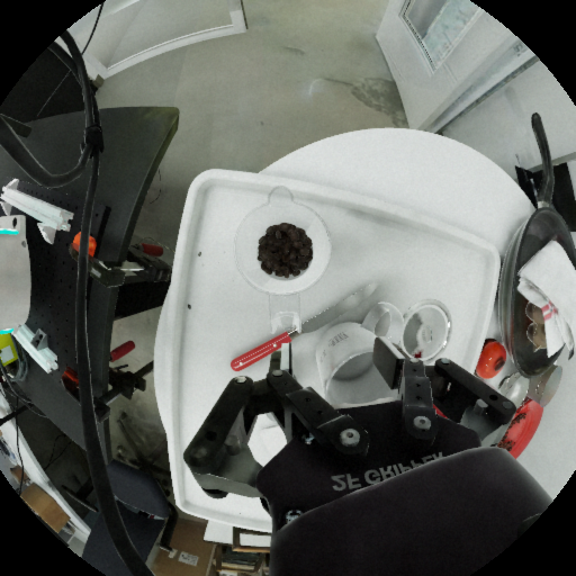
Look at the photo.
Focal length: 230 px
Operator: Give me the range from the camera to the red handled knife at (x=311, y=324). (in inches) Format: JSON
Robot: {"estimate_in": 11.0}
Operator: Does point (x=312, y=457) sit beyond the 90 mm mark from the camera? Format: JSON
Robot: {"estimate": false}
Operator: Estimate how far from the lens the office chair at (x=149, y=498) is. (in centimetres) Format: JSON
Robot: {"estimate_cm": 74.3}
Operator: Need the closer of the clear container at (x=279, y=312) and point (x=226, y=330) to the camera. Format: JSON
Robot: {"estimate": "clear container at (x=279, y=312)"}
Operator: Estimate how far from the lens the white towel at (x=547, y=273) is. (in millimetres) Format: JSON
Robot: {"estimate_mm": 227}
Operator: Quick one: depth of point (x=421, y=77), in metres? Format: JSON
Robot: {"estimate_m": 0.654}
